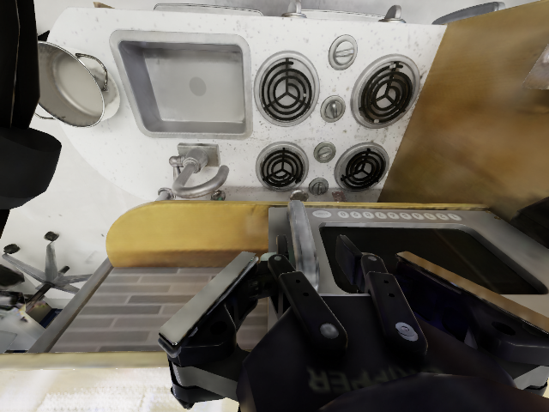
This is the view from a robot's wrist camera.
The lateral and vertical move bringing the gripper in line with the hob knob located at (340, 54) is 9.1 cm right and 24.9 cm up.
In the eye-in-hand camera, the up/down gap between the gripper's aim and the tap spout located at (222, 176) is 3.8 cm up.
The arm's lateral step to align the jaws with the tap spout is 11.8 cm left.
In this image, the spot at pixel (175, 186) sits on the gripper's left.
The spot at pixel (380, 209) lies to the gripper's right.
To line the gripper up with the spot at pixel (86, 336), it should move 26.8 cm left and 14.9 cm down.
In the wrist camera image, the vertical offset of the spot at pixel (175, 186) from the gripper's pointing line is 2.2 cm up.
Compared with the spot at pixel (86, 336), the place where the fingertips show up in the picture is higher.
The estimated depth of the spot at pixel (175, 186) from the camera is 33.1 cm.
